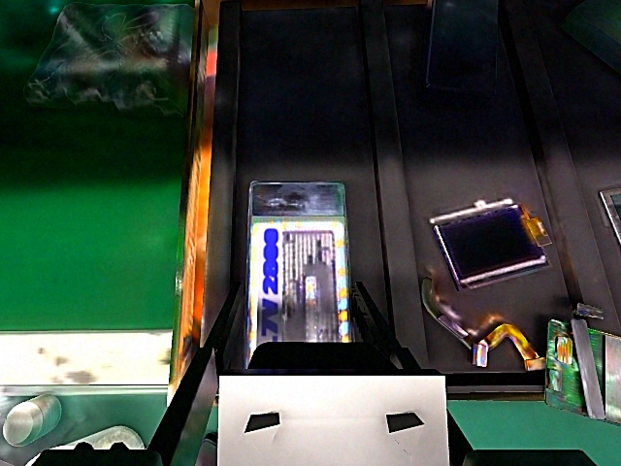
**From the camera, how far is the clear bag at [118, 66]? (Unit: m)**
0.268 metres.

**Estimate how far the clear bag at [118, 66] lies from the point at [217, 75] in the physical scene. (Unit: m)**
0.151 metres.

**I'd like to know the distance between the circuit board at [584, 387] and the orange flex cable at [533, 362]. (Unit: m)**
0.026 metres.

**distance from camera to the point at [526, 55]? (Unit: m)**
0.237 metres.

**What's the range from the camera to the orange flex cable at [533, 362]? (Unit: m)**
0.182 metres.

